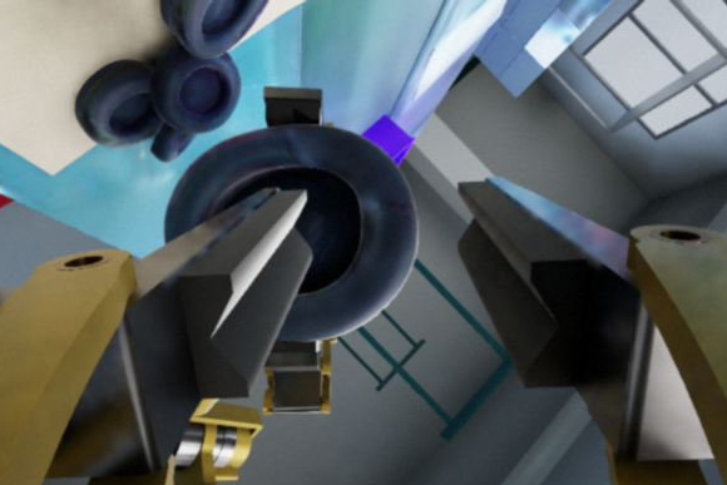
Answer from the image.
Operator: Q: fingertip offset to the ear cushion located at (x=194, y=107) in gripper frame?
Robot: Left 175 mm, up 28 mm, forward 326 mm.
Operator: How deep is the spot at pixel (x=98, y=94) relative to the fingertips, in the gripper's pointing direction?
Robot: Around 248 mm.
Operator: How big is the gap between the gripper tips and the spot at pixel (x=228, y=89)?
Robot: Around 375 mm.
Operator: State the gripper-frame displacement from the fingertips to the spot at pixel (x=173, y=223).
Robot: Left 77 mm, down 11 mm, forward 37 mm.
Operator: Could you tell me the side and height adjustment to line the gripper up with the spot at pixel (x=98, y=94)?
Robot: Left 219 mm, up 38 mm.
